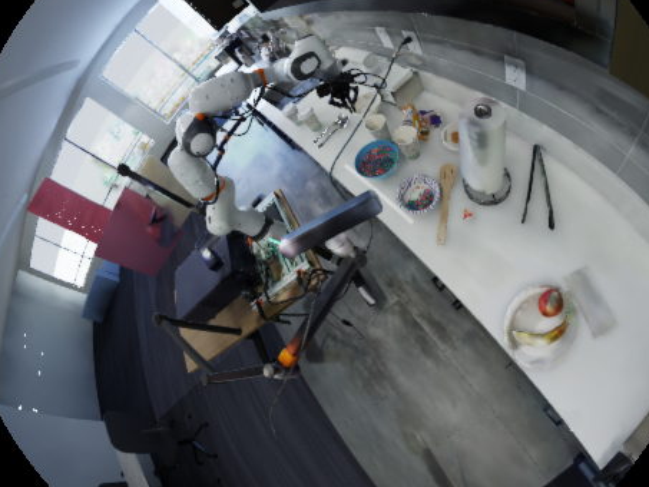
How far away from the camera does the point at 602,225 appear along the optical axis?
0.46 meters

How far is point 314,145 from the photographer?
121.7 centimetres

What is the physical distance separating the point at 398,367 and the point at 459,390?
41.1 centimetres

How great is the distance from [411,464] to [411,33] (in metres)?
2.24

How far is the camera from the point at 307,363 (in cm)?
180.4

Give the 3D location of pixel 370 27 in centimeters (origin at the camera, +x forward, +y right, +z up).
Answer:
(86.0, 19.5, 94.8)

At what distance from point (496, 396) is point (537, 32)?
1.64m

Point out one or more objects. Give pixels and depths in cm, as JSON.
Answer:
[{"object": "banana", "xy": [529, 338], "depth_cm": 50.1}, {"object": "apple", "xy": [550, 304], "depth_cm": 46.4}, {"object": "paper towel roll", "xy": [489, 159], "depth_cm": 54.1}, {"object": "paper napkin", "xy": [598, 308], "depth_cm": 41.8}, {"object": "wooden slotted spatula", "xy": [447, 188], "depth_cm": 78.5}, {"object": "plate", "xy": [519, 318], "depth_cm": 55.5}]

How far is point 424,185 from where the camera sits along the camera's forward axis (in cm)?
84.0

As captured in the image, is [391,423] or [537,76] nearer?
[537,76]

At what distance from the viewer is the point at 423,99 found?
963 mm

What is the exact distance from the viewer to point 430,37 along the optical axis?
66.5cm

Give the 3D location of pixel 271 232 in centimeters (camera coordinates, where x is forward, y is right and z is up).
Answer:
(110.2, -22.7, 4.5)

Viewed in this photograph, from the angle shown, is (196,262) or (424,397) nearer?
(196,262)

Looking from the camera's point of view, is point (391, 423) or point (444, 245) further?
point (391, 423)

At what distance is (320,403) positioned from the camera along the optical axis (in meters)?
1.64

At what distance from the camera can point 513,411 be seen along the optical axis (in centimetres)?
99.1

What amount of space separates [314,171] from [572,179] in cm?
213.1
